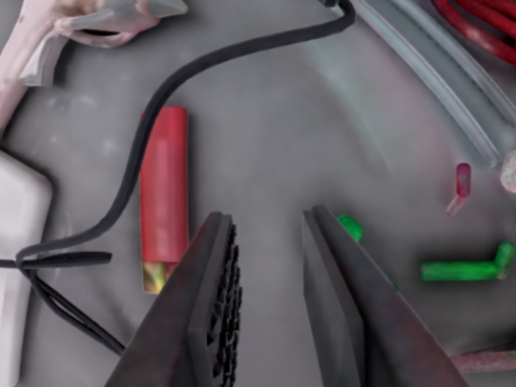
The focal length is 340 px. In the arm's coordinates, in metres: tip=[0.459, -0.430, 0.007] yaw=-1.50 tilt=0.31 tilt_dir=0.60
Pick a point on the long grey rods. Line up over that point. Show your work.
Long grey rods: pixel (373, 16)
Where the gripper would land: (288, 236)
Gap right in the image ≈ 0.044 m
Gap up in the image ≈ 0.089 m
Image right, in the arm's axes = (cos(yaw), sin(yaw)) = (cos(-1.50), sin(-1.50)) = (0.071, -0.997)
Image up, in the arm's axes = (-sin(yaw), cos(yaw)) = (0.997, 0.071)
Move = gap right × image right + gap up × image up = 0.044 × (0.071, -0.997) + 0.089 × (0.997, 0.071) = (0.092, -0.038) m
Target = tip + move = (0.459, -0.430) + (0.092, -0.038) = (0.551, -0.468) m
Length of the move = √(0.092² + (-0.038)²) = 0.100 m
Lined up before the move (within 0.02 m)? 0.100 ≥ 0.02, so no
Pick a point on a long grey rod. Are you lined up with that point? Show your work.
Long grey rod: pixel (427, 21)
Where the gripper would land: (288, 236)
Gap right in the image ≈ 0.068 m
Gap up in the image ≈ 0.087 m
Image right, in the arm's axes = (cos(yaw), sin(yaw)) = (cos(-1.50), sin(-1.50)) = (0.071, -0.997)
Image up, in the arm's axes = (-sin(yaw), cos(yaw)) = (0.997, 0.071)
Move = gap right × image right + gap up × image up = 0.068 × (0.071, -0.997) + 0.087 × (0.997, 0.071) = (0.092, -0.062) m
Target = tip + move = (0.459, -0.430) + (0.092, -0.062) = (0.551, -0.492) m
Length of the move = √(0.092² + (-0.062)²) = 0.111 m
Lined up (within 0.02 m)? 0.111 ≥ 0.02, so no
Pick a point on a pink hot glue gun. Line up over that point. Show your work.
Pink hot glue gun: pixel (129, 8)
Where the gripper would land: (288, 236)
Gap right in the image ≈ -0.054 m
Gap up in the image ≈ 0.101 m
Image right, in the arm's axes = (cos(yaw), sin(yaw)) = (cos(-1.50), sin(-1.50)) = (0.071, -0.997)
Image up, in the arm's axes = (-sin(yaw), cos(yaw)) = (0.997, 0.071)
Move = gap right × image right + gap up × image up = -0.054 × (0.071, -0.997) + 0.101 × (0.997, 0.071) = (0.097, 0.061) m
Target = tip + move = (0.459, -0.430) + (0.097, 0.061) = (0.556, -0.369) m
Length of the move = √(0.097² + 0.061²) = 0.115 m
Lined up before the move (within 0.02 m)? 0.115 ≥ 0.02, so no
